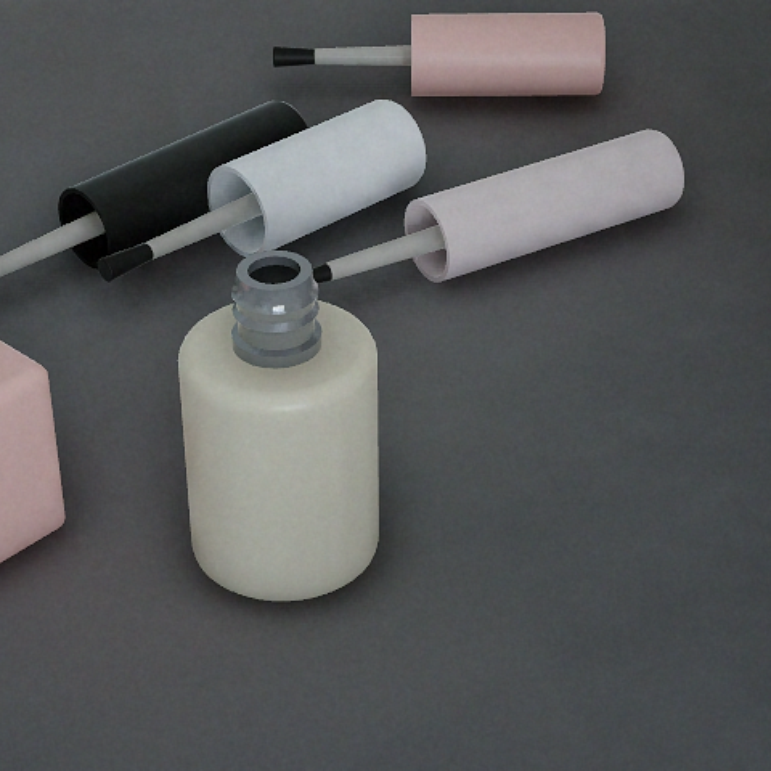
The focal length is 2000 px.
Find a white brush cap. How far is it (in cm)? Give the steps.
Location: (265, 190)
Opposite edges: (240, 157), (279, 247)
Span in pixels = √((279 − 240)² + (247 − 157)²) = 98 px
Physical span ≈ 1.8 cm
Depth = focal length × physical span ÷ span in pixels = 2000 × 1.8 ÷ 98 = 36.7 cm
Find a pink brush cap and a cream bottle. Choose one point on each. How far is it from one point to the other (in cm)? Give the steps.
Pink brush cap: pixel (532, 48), depth ≈ 42.5 cm
Cream bottle: pixel (304, 500), depth ≈ 29.0 cm
Difference in the image plane ≈ 10.1 cm
Depth difference = 42.5 − 29.0 = 13.5 cm
Total distance = √(difference in the image plane² + depth difference²) = √(10.1² + 13.5²) = 16.9 cm
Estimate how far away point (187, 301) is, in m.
0.373
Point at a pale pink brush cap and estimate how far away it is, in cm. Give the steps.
Location: (545, 206)
Opposite edges: (484, 178), (509, 258)
Span in pixels = √((509 − 484)² + (258 − 178)²) = 84 px
Physical span ≈ 1.6 cm
Depth = focal length × physical span ÷ span in pixels = 2000 × 1.6 ÷ 84 = 38.1 cm
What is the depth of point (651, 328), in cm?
36.1
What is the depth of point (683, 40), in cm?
45.8
